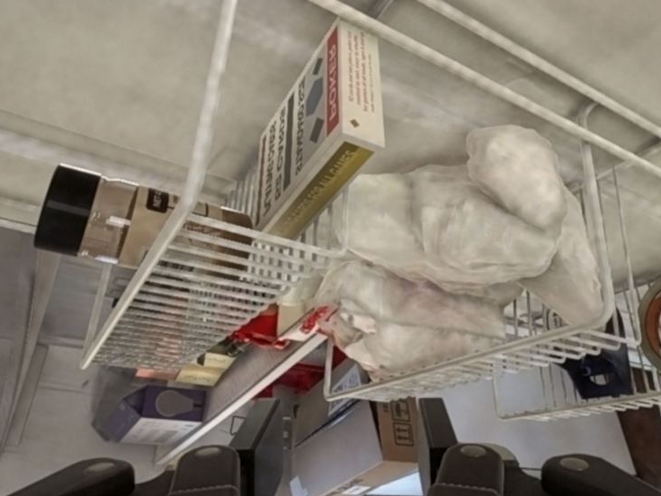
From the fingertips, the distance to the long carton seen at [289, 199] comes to 9.9 centimetres.
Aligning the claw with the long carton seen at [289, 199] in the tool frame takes 2.8 centimetres left and 7.1 centimetres up.
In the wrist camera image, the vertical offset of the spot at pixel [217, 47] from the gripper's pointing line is 11.9 centimetres up.
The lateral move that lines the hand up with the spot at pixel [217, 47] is 4.6 centimetres left.
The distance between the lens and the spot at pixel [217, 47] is 17.7 centimetres.
